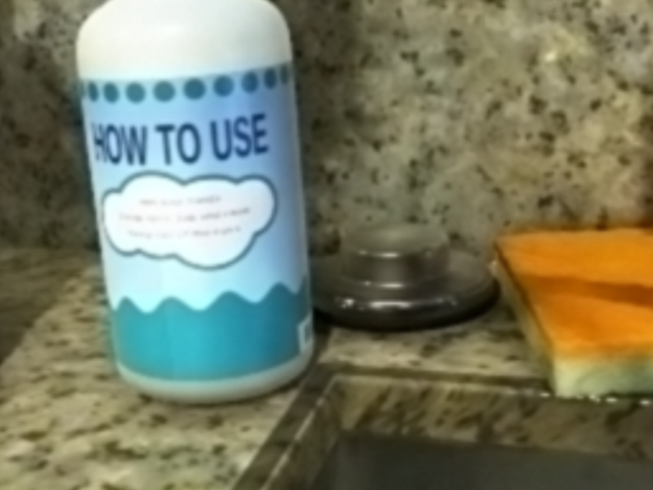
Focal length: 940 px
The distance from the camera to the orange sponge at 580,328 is 29.5 cm.
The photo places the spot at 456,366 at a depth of 31.6 cm.
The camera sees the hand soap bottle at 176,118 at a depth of 26.5 cm.
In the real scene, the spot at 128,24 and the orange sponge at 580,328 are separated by 16.3 cm, point to point.
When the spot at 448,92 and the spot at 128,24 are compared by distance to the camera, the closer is the spot at 128,24.
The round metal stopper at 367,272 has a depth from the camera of 36.1 cm.
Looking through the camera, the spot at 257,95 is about 27.4 cm away.
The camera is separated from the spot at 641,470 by 29.1 cm.
